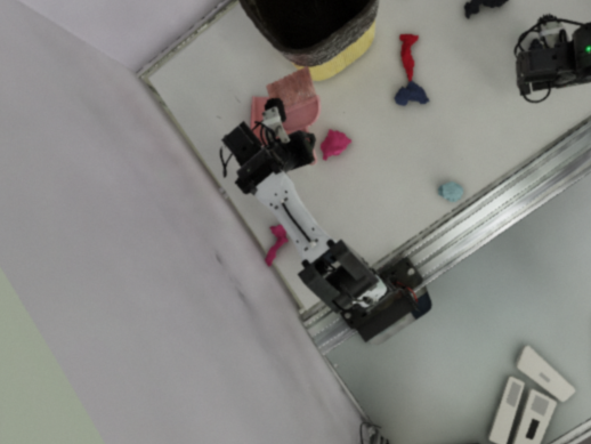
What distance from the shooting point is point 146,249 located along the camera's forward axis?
837 millimetres

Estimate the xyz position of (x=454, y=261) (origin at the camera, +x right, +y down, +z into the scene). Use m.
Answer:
(0.359, 0.091, 1.362)

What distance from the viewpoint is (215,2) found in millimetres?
1494

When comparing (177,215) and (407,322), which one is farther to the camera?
(407,322)

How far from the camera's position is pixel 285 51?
114.6 centimetres

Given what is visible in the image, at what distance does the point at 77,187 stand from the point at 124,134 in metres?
0.362

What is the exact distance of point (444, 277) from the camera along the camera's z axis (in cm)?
136.5

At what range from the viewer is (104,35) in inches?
52.24

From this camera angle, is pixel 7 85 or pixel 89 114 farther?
pixel 89 114

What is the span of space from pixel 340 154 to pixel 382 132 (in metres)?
0.109

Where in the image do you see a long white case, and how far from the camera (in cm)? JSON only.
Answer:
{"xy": [500, 435], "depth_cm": 131.8}

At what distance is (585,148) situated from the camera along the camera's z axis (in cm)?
133.1

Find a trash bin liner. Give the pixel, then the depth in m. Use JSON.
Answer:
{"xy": [302, 15], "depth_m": 1.446}

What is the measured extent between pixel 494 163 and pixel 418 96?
229 millimetres

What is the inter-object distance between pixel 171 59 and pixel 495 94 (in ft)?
2.548

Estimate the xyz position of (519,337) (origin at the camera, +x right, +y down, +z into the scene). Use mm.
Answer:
(496, 256, 1333)

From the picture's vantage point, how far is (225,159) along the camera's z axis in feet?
4.836

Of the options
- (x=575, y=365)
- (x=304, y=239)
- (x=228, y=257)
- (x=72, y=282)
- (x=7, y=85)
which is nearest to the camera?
(x=72, y=282)

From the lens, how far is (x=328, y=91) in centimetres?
143.5

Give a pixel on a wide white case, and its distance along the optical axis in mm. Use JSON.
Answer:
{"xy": [535, 417], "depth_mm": 1307}
